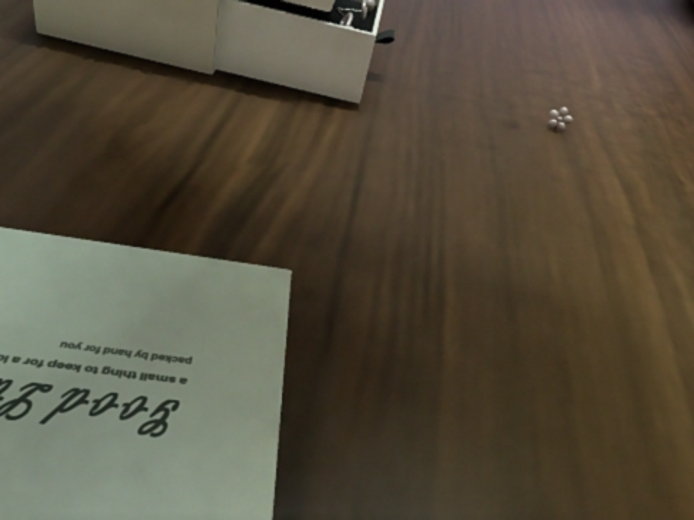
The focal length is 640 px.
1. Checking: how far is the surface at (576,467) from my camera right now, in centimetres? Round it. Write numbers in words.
Sixteen centimetres
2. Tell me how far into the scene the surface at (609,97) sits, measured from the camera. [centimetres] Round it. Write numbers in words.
Thirty-four centimetres
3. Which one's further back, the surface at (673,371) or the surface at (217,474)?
The surface at (673,371)
